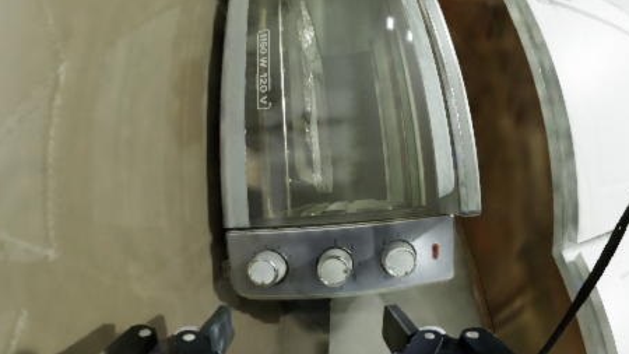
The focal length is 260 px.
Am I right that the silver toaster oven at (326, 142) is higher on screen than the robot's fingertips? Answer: yes
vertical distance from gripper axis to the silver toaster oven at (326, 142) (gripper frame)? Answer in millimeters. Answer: 125 mm up
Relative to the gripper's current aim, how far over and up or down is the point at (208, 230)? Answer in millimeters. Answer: 118 mm to the left and 30 mm up
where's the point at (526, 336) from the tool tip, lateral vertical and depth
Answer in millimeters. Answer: 350 mm to the right, 169 mm down and 130 mm forward
